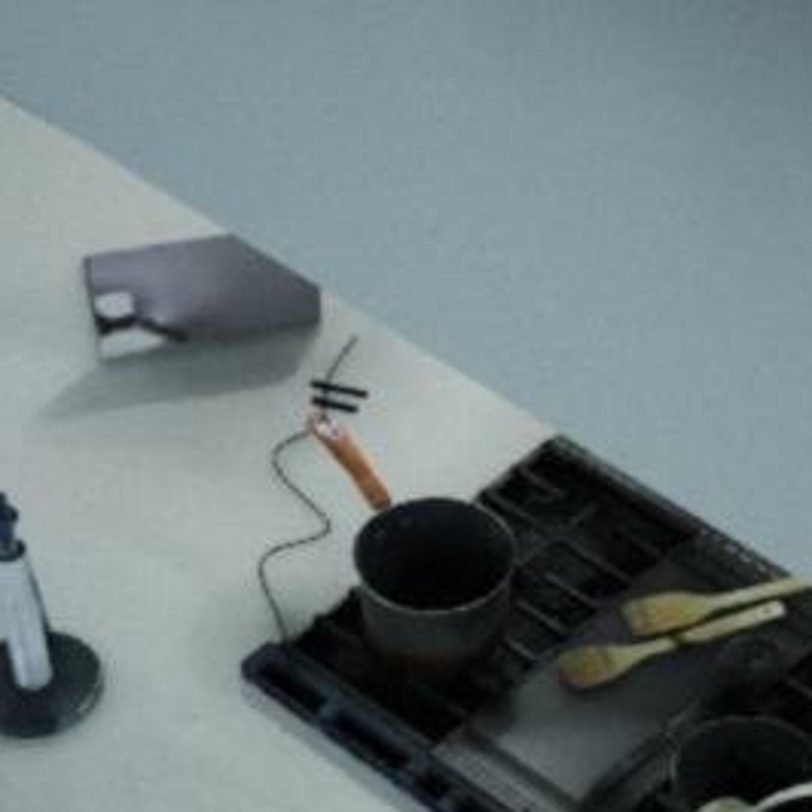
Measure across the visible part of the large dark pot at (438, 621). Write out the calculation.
Physical span ~ 17.5 cm
Opposite edges: (351, 552), (490, 512)
Span in pixels = sqrt((490 - 351)**2 + (552 - 512)**2) = 145 px
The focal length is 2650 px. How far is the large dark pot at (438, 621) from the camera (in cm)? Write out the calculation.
Depth = focal length * physical span / span in pixels = 2650 * 17.5 / 145 = 319.8 cm
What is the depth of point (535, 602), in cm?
330.8
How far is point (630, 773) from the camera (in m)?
3.043
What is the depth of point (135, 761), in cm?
309.4
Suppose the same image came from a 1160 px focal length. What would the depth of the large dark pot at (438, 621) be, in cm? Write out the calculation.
Depth = focal length * physical span / span in pixels = 1160 * 17.5 / 145 = 140.0 cm
